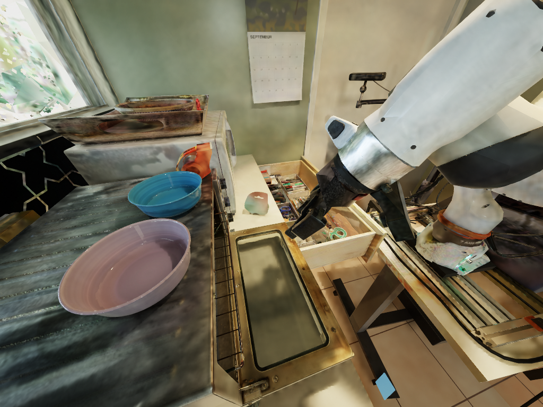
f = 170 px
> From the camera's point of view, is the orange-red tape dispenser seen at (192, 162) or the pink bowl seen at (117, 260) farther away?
The orange-red tape dispenser.
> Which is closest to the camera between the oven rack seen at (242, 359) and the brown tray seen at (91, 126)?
The oven rack.
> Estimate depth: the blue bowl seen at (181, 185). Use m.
0.354 metres.
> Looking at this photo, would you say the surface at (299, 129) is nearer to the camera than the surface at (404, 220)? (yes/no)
No.
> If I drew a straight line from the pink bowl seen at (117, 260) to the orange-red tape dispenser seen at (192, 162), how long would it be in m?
0.221 metres.
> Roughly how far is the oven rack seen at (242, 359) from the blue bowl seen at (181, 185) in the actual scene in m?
0.313 metres.
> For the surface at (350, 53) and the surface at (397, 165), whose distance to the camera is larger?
The surface at (350, 53).
